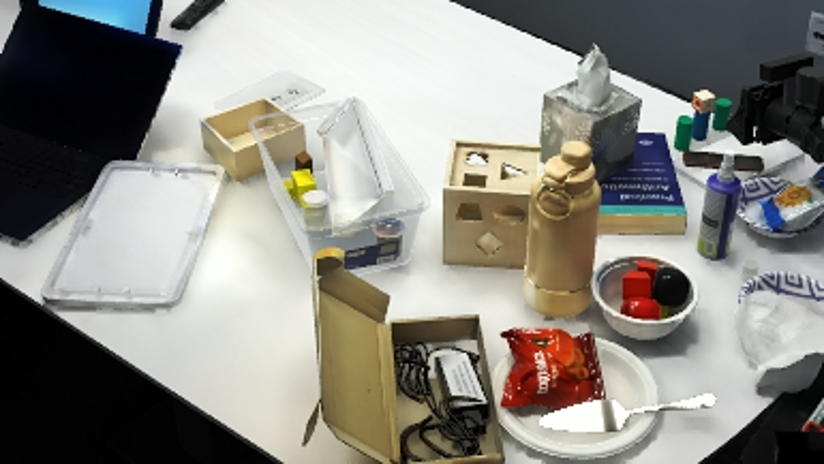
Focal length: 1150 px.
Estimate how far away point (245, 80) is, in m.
2.161
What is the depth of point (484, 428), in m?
1.441
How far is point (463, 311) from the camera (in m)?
1.647
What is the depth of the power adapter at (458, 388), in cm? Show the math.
Physical size ≈ 5.3 cm
Endpoints: (441, 392), (481, 383)
Apparent size = √((481 − 441)² + (392 − 383)²) = 41 px
Distance from the camera = focal length × physical size / apparent size = 1150 × 5.3 / 41 = 148.7 cm
